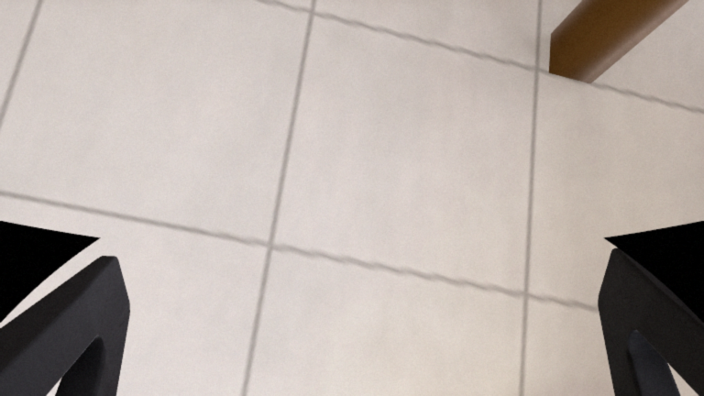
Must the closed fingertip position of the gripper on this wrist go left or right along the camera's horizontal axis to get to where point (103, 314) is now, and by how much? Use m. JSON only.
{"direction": "left", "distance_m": 0.045}

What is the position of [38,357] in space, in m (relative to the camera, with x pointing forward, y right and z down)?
(0.100, -0.043, 0.022)

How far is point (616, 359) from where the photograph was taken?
12.6 cm

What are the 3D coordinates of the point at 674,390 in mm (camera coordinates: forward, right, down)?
(118, 53, 31)

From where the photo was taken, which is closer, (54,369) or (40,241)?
(40,241)

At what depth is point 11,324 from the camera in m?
0.10

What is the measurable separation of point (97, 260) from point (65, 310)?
2.0 centimetres

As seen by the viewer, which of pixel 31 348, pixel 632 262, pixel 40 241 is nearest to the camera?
pixel 40 241

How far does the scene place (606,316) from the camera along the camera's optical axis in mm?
131

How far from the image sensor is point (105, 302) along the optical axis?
125mm

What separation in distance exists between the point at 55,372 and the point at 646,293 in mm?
90

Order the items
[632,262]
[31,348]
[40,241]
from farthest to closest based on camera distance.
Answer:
[632,262] → [31,348] → [40,241]

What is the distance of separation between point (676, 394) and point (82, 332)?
9.6 cm

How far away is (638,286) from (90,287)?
0.291 ft

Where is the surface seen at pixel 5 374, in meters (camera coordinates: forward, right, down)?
(0.092, -0.044, 0.022)

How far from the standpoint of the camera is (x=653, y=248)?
0.66 inches

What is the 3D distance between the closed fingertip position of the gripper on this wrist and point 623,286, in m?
0.05

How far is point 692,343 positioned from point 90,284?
0.09 meters

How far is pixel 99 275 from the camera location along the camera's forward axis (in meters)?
0.12

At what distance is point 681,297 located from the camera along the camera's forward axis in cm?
1.6

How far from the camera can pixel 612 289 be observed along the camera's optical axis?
128 mm

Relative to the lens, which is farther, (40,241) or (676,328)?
(676,328)

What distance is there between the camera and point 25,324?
103mm

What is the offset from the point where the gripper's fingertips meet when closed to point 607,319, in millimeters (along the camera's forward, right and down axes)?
(-3, 44, 7)

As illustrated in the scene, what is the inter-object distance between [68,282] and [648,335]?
0.09m

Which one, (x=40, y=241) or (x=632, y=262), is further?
(x=632, y=262)
